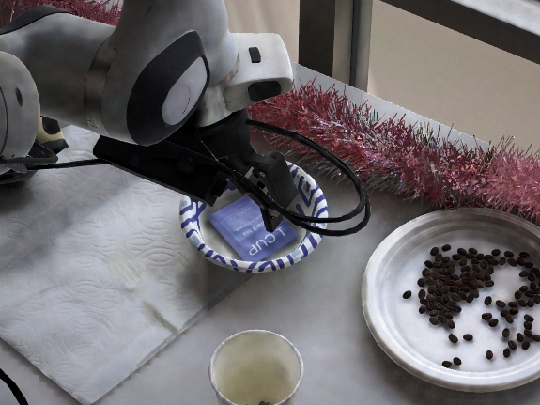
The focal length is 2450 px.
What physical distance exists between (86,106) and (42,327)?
14.11 inches

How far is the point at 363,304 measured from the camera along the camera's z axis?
242.7cm

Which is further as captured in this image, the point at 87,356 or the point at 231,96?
the point at 87,356

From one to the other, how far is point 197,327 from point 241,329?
0.044 metres

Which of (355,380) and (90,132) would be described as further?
(90,132)

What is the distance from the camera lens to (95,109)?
7.029ft

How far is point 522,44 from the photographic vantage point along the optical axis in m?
2.617

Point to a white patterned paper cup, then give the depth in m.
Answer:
[274, 372], 2.329 m

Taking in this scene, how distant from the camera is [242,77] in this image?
7.370 feet

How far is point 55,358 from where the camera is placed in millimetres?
2409

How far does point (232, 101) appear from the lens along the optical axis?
225.1cm

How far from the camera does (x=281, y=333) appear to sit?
2.433 m

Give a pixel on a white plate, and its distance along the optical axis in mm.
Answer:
[474, 373], 2387 mm

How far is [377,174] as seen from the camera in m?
2.518

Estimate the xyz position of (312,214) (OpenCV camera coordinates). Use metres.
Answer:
(0.043, 0.012, 2.488)

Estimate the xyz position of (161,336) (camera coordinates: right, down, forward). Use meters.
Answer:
(-0.108, 0.133, 2.425)

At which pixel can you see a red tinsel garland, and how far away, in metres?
(391, 147), 2.518 metres

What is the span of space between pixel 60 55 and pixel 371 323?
0.456 meters

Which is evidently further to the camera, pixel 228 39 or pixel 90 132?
pixel 90 132

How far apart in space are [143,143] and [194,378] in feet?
1.092
